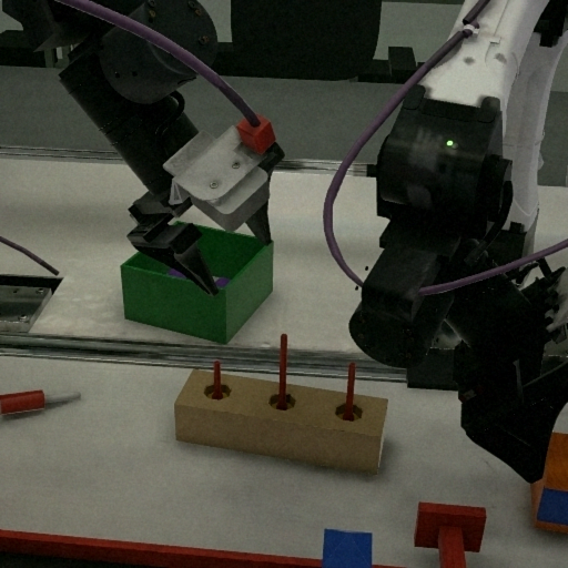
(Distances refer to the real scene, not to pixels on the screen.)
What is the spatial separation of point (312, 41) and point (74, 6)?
2.15 m

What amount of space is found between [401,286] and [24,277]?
2.234 ft

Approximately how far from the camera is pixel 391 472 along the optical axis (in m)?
0.74

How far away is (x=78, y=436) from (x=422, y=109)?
446 mm

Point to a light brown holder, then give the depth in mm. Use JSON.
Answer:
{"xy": [322, 439], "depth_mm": 727}

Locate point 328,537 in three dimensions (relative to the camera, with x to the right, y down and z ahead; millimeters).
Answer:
(28, 156, 504)

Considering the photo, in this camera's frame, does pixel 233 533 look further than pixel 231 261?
No

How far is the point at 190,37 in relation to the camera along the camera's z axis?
1.694 ft

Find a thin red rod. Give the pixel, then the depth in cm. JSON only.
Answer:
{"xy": [347, 416], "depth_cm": 73.8}

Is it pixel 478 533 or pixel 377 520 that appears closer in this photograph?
pixel 478 533

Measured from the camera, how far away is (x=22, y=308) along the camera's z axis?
3.081 ft

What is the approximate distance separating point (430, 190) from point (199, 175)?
0.15 m

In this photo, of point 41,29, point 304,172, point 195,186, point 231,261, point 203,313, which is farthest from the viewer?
point 304,172

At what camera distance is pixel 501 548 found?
26.09 inches

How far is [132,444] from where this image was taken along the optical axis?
76.1 cm

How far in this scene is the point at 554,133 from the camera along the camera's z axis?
1.65 meters

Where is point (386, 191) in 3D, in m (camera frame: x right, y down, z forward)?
(0.070, -0.063, 0.554)

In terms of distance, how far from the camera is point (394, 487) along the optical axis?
0.72 meters

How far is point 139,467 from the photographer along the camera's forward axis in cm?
73.4
